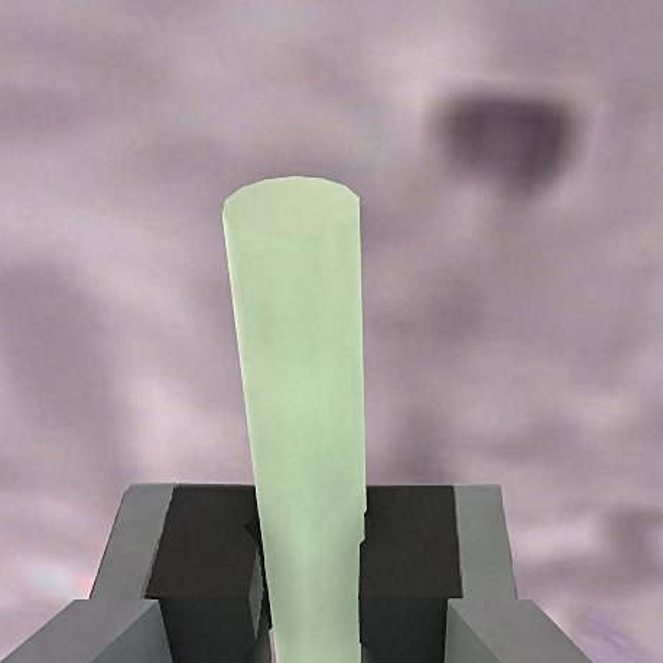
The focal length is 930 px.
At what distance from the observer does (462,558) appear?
3.36 inches

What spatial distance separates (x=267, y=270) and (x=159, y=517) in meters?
0.033

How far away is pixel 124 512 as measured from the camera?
0.093m

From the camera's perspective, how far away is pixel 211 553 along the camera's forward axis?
3.44 inches

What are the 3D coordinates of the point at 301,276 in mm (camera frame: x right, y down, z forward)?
(-2, -4, 72)

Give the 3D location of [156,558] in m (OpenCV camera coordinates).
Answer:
(-0.016, 0.021, 0.087)

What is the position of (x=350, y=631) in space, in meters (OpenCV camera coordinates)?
(0.002, 0.032, 0.098)

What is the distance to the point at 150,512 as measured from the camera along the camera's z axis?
92 millimetres

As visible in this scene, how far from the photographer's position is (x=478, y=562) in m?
0.085

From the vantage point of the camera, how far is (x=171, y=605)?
0.276 ft

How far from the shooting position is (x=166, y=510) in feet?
0.304

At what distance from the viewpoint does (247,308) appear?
76 millimetres

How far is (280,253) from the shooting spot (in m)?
0.071

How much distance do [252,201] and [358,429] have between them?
0.023 m

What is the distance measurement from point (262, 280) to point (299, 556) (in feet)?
0.101

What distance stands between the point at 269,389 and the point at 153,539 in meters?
0.022
